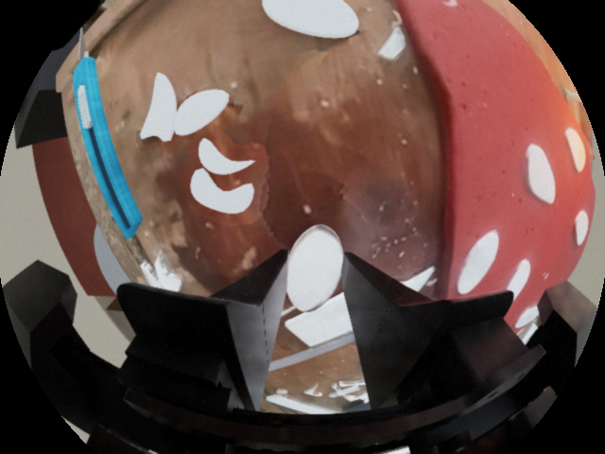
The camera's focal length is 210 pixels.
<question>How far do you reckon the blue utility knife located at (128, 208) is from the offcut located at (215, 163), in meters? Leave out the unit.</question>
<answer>0.069</answer>
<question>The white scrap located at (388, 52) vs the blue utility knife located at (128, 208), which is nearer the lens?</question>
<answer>white scrap</answer>
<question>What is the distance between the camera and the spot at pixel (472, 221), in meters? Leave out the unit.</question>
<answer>0.094</answer>
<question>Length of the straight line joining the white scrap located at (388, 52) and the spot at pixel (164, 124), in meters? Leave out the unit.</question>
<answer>0.120</answer>
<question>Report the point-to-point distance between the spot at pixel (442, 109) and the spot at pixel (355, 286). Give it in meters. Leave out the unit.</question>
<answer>0.100</answer>
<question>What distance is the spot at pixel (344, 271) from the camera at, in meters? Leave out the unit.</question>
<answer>0.099</answer>
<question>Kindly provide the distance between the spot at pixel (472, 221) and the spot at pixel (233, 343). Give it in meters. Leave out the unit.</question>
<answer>0.128</answer>
